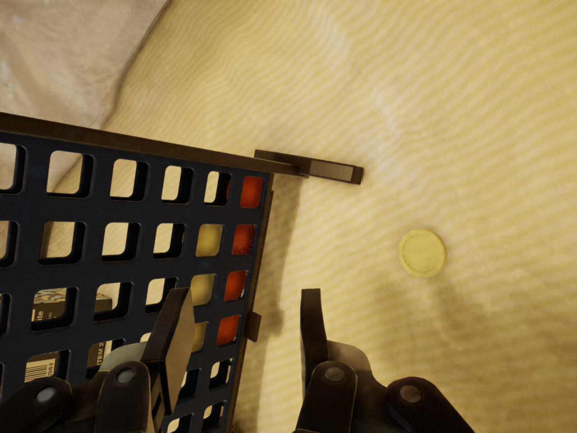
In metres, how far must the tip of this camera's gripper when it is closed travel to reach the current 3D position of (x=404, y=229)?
0.173

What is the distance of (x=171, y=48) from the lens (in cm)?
45.9

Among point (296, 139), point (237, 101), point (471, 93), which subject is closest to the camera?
point (471, 93)

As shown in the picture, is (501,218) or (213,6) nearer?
(501,218)

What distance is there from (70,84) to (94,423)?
1.665 feet

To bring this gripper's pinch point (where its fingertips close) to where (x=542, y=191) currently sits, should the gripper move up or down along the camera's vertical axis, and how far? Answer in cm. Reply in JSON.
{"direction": "up", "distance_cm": 4.9}

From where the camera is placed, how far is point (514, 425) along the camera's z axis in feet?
0.845

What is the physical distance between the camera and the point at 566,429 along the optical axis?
0.239 meters

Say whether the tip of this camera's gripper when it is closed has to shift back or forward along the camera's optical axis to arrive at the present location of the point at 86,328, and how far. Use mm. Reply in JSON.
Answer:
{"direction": "forward", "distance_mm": 79}

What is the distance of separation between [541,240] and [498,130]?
2.68 inches

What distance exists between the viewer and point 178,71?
444 mm

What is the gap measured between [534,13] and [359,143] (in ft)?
0.439

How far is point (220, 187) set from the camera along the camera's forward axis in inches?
12.07

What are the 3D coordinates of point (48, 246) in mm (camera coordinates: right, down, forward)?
(-356, 44, 647)

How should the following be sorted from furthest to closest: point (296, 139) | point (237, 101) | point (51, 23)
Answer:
point (51, 23) → point (237, 101) → point (296, 139)

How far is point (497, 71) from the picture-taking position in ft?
0.844

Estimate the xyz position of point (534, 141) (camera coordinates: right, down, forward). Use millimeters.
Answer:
(140, -43, 249)

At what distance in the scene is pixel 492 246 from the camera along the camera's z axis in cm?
26.0

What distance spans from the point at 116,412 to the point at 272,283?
27.8cm

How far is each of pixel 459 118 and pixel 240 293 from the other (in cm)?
19.8

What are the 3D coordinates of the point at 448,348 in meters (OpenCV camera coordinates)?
(0.104, 0.086, 0.284)

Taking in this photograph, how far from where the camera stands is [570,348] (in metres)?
0.235

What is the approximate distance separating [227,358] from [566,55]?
0.293 metres

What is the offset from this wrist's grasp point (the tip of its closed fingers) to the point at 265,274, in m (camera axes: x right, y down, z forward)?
(-0.005, 0.016, 0.222)

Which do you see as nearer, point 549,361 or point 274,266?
point 549,361

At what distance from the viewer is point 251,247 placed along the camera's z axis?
0.332 meters
